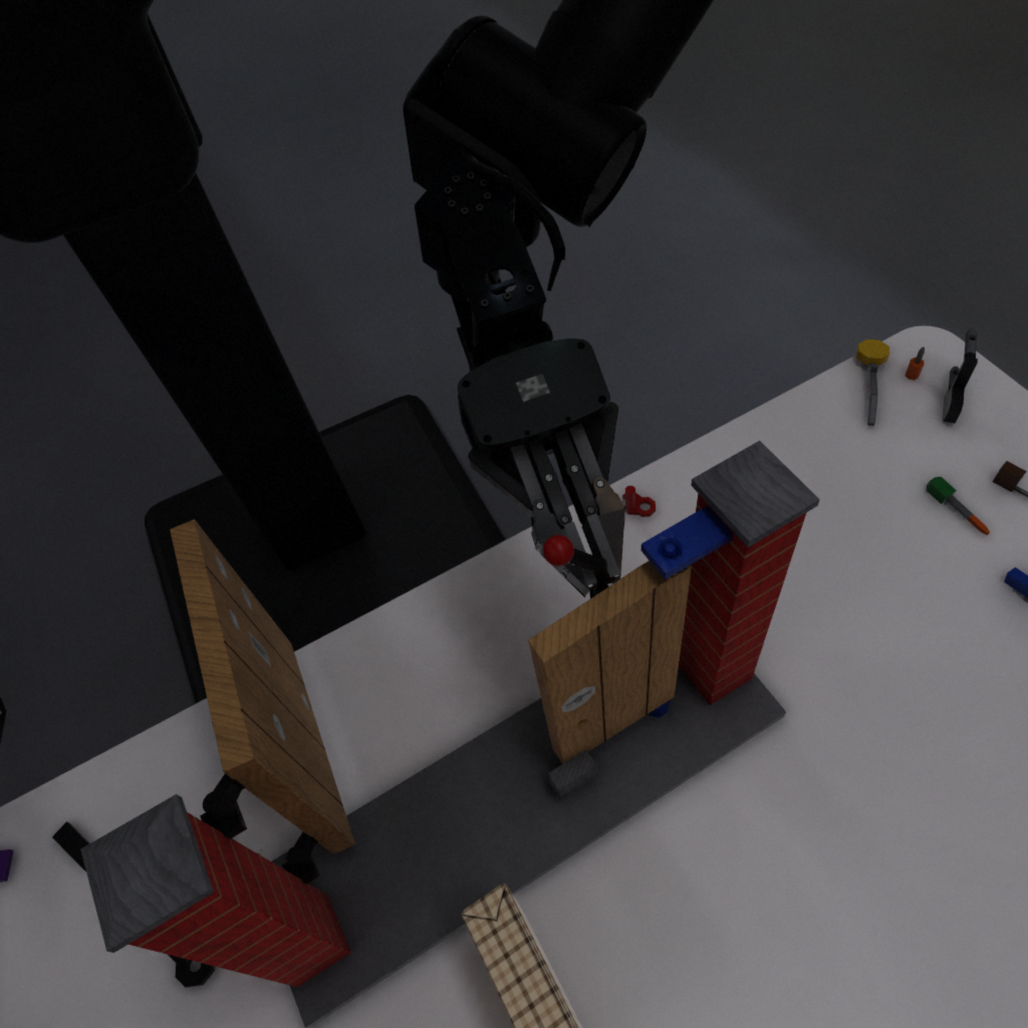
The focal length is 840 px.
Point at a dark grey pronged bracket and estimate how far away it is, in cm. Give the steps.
Location: (968, 366)
Edge pixels: (945, 421), (975, 330)
Size in the image = sqrt((975 - 945)^2 + (421 - 330)^2) = 96 px
Physical size: about 8.2 cm
Depth = focal length * physical size / size in the image = 840 * 8.2 / 96 = 71.7 cm
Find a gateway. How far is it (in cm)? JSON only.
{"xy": [395, 907], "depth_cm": 57.4}
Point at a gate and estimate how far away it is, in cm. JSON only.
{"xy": [620, 640], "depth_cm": 47.8}
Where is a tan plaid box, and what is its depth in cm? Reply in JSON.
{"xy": [538, 985], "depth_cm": 45.8}
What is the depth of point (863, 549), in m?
0.697
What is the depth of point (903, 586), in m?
0.675
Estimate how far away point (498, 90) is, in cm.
49.1
